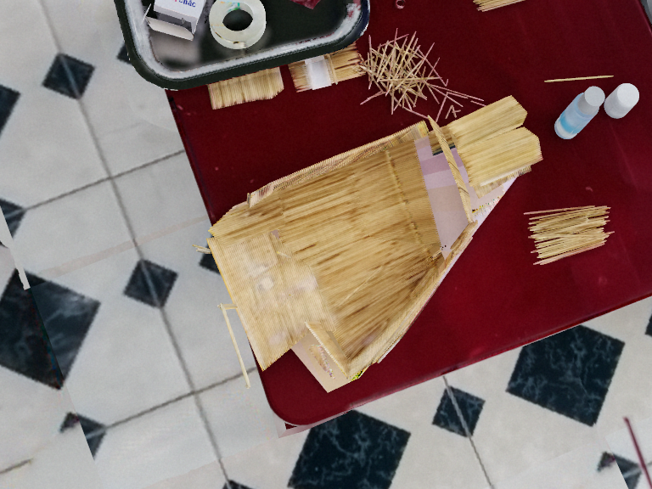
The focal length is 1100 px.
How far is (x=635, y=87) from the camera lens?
3.082 ft

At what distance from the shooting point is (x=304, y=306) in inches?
35.65

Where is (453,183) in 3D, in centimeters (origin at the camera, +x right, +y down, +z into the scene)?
(11.0, -5.2, 94.6)

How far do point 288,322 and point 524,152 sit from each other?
0.238 meters

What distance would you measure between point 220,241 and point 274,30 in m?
0.198

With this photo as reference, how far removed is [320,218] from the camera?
3.027ft

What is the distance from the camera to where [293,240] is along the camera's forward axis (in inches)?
36.16

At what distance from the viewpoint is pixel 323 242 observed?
3.015 feet

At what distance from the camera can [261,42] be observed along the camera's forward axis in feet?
3.160

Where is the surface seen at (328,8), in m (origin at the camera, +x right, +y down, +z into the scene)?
(0.003, -0.208, 0.972)

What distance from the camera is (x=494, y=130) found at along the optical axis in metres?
0.895

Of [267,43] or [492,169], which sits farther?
[267,43]

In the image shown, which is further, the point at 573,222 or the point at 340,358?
the point at 573,222

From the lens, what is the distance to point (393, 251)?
919 mm

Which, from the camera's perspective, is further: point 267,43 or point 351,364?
point 267,43

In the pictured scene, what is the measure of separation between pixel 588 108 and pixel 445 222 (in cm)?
15.3

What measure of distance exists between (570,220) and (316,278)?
226 millimetres
